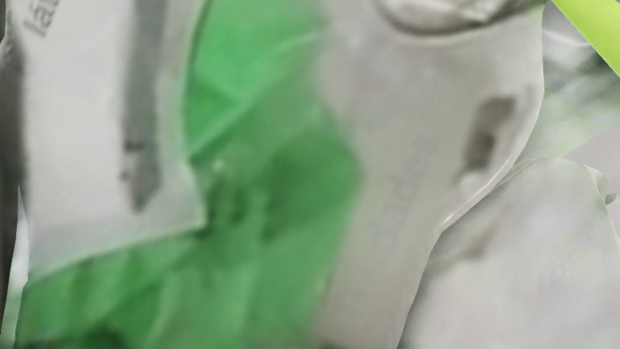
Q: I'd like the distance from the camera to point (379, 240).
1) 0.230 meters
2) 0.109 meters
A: 2) 0.109 meters
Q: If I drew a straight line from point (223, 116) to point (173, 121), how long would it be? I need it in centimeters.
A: 1.2 centimeters
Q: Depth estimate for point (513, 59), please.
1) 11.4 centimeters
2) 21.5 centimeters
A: 1) 11.4 centimeters
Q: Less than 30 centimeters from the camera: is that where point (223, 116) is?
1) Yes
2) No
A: 1) Yes
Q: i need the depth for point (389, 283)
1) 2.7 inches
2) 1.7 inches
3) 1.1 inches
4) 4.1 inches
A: 4) 4.1 inches
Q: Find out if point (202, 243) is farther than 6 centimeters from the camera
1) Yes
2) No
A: 1) Yes
